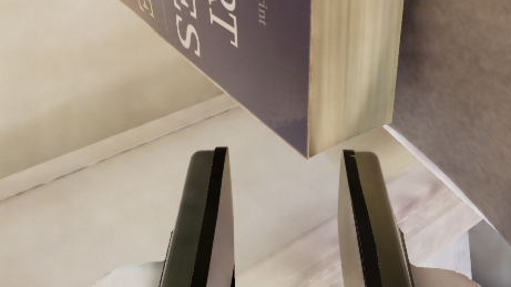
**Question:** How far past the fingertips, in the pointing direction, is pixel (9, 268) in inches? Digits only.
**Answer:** 5.5

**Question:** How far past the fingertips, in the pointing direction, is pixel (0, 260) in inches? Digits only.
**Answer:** 5.9

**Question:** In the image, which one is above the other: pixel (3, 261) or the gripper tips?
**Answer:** the gripper tips

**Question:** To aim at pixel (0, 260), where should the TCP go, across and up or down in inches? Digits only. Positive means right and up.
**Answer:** (-7.3, -7.9)

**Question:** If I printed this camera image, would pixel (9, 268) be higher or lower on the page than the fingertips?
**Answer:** lower

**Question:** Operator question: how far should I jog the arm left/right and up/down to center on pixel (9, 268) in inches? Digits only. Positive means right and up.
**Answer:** (-6.8, -7.7)

